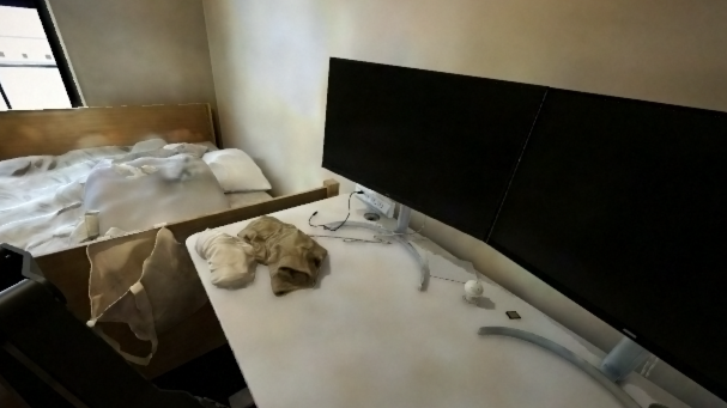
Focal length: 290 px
Prompt: what depth is the crumpled brown cloth at pixel [290, 244] at
Use m. Leave out the unit.
Response: 0.802

Prompt: The monitor at pixel [654, 266] is how far from the camera? Use m. Leave out the unit.
Response: 0.493

Prompt: How far from pixel [473, 64] is the monitor at pixel [654, 266]? Use m. Leave out the unit.
Response: 0.627

Prompt: What is the depth value of pixel [323, 162]? Use m. Leave out the unit.
Response: 1.056

Prompt: Work out how far the tote bag at pixel [135, 269] is from the camera's viewpoint. Use m. Leave out the unit.
Response: 0.887

